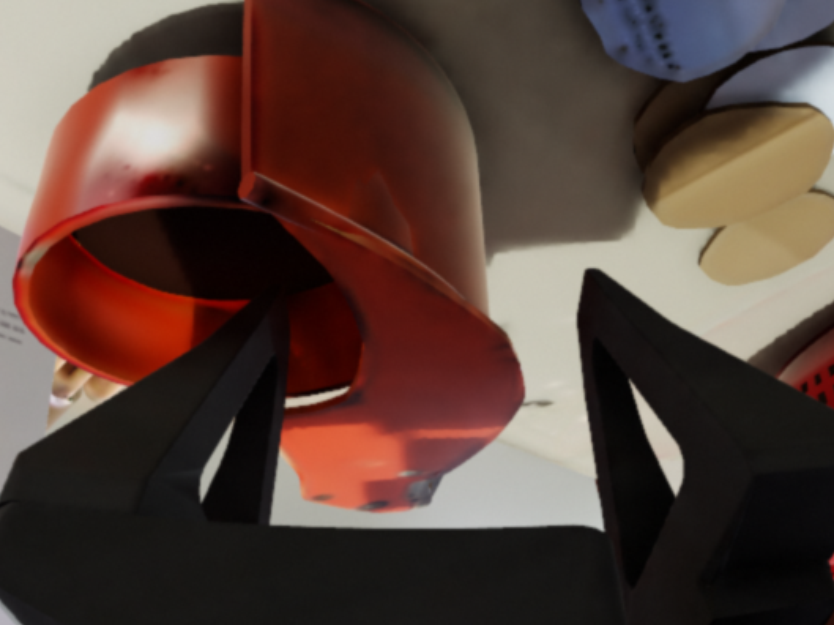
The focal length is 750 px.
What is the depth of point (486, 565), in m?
0.070
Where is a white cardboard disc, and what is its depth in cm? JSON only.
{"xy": [694, 13], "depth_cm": 13.8}
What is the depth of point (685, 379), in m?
0.095
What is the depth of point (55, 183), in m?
0.108
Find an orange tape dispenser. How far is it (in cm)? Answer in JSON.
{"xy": [164, 169], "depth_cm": 10.1}
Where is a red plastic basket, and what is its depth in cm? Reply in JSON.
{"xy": [833, 346], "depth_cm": 27.9}
